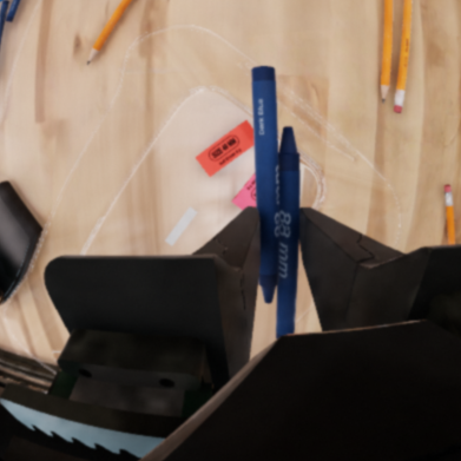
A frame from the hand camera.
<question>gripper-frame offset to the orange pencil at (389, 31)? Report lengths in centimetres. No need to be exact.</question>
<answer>11 cm right / 10 cm up / 14 cm forward</answer>
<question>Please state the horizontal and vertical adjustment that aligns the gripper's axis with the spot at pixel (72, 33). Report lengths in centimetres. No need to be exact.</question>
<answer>17 cm left / 11 cm up</answer>
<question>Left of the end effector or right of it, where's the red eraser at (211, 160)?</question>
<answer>left</answer>
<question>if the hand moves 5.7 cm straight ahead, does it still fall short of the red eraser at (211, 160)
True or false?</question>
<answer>true</answer>
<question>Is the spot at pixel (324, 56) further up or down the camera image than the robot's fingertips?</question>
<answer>up</answer>
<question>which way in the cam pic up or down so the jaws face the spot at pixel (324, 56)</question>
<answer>up</answer>
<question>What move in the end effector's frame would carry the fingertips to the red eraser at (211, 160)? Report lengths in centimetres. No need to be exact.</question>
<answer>4 cm left / 1 cm down / 12 cm forward</answer>
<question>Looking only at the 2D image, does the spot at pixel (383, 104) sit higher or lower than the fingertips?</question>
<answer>higher</answer>
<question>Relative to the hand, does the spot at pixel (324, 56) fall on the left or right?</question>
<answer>right</answer>
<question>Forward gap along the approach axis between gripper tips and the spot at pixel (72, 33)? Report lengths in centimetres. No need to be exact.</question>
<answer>~15 cm</answer>
